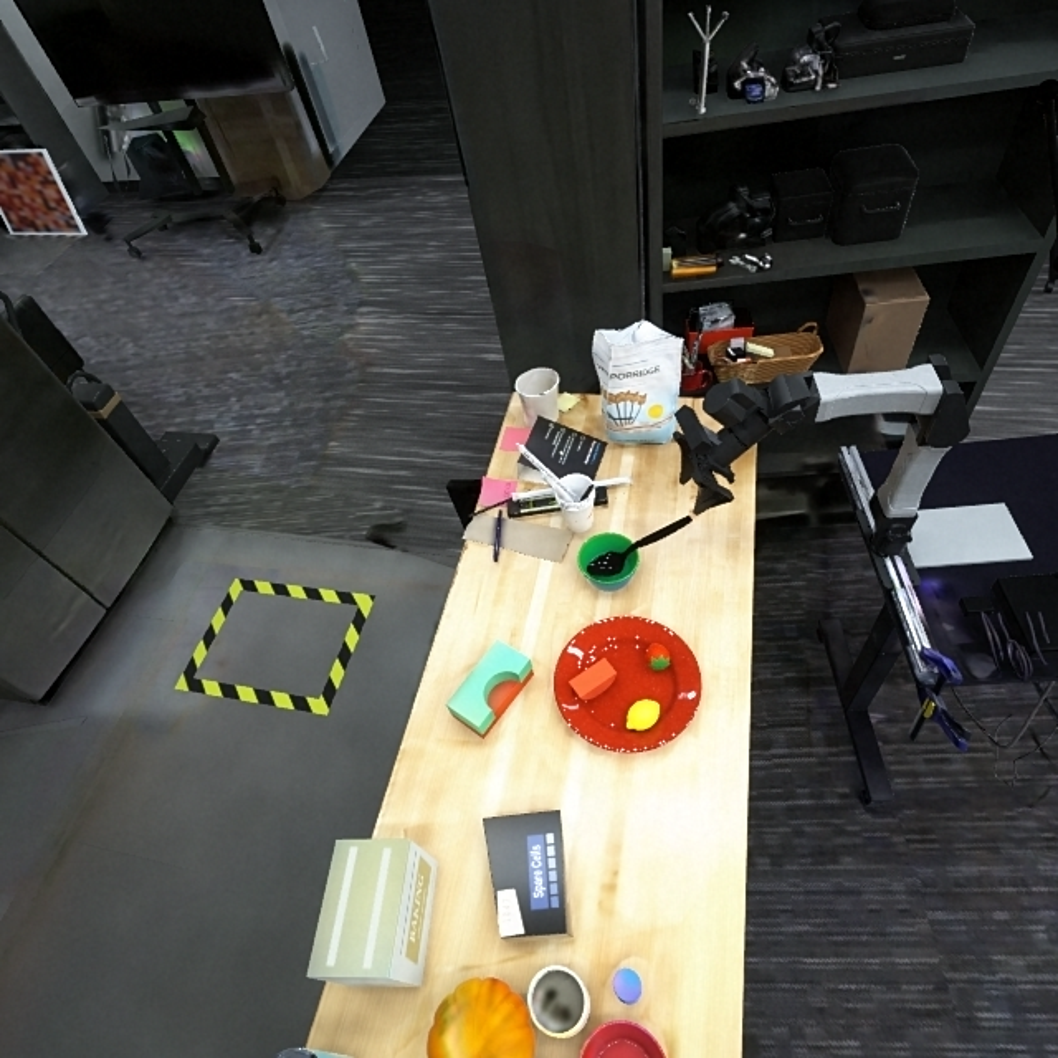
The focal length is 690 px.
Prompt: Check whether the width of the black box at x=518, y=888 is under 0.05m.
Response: No

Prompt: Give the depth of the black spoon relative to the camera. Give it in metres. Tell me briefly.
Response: About 1.384m from the camera.

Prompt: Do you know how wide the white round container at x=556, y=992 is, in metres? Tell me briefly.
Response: About 0.086m, judging by the image.

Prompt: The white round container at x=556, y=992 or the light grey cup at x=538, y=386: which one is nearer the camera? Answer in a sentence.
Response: It looks like the white round container is nearer.

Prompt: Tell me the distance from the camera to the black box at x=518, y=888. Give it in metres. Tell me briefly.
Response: Maybe 1.032m.

